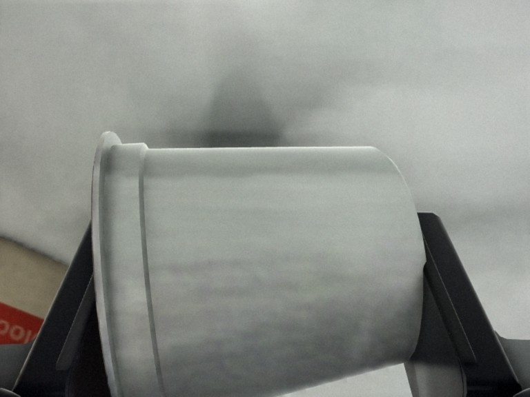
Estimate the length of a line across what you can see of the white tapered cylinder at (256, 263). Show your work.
True size ~ 4.4 cm
Opposite edges: (93, 263), (424, 263)
Size in the image = 424 - 93 = 331 px
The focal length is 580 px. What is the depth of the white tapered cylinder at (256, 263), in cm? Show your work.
Depth = focal length * true size / size in the image = 580 * 4.4 / 331 = 7.7 cm
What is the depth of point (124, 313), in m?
0.071
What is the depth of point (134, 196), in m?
0.076
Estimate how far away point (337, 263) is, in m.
0.078
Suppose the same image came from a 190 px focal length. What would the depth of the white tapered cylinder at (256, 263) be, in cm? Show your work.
Depth = focal length * true size / size in the image = 190 * 4.4 / 331 = 2.5 cm
